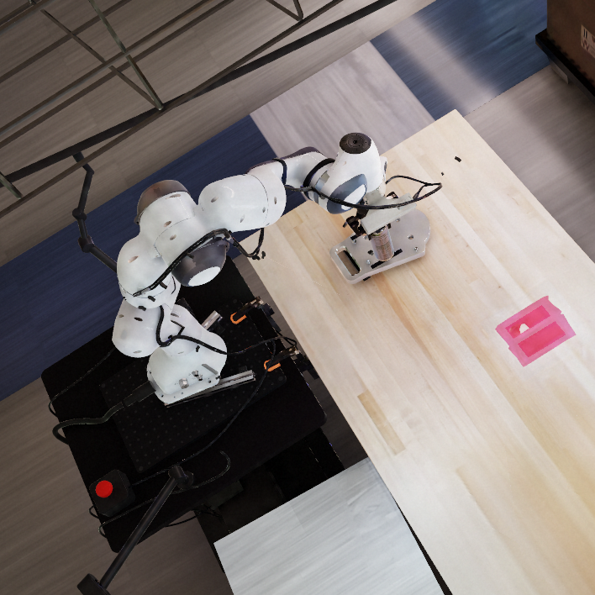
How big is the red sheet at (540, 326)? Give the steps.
Actual size ~ 21.6 cm
Endpoints: (500, 353), (572, 307)
Size in pixels = sqrt((572 - 500)**2 + (353 - 307)**2) = 85 px
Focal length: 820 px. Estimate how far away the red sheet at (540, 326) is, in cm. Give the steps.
Depth = focal length * actual size / size in pixels = 820 * 21.6 / 85 = 208.4 cm
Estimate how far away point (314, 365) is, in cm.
217.8
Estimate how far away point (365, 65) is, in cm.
351.8
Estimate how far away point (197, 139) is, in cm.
358.3
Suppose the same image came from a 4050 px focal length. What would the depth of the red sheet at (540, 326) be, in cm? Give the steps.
Depth = focal length * actual size / size in pixels = 4050 * 21.6 / 85 = 1029.2 cm
